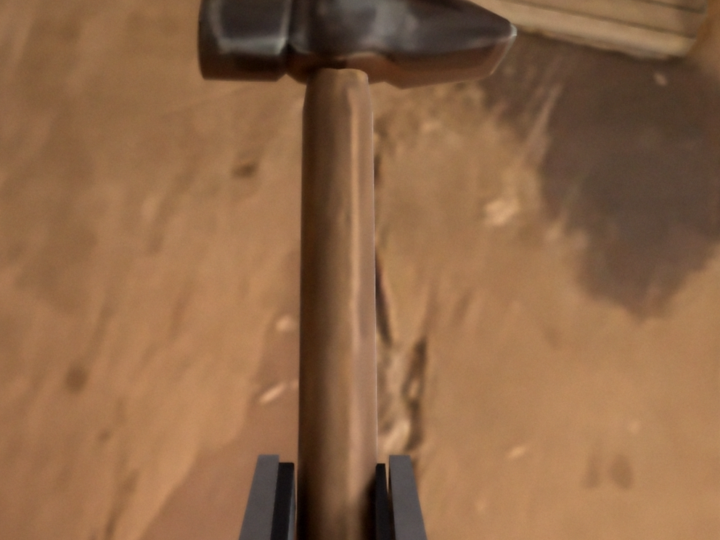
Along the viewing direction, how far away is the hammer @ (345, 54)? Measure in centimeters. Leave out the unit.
15.9
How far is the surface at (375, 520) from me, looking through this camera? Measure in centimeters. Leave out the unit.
14.9
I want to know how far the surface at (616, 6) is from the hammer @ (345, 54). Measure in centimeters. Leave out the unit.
15.1
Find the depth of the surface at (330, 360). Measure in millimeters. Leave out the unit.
150
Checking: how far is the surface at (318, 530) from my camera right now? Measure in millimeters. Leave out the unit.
145
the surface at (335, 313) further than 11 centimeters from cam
Yes
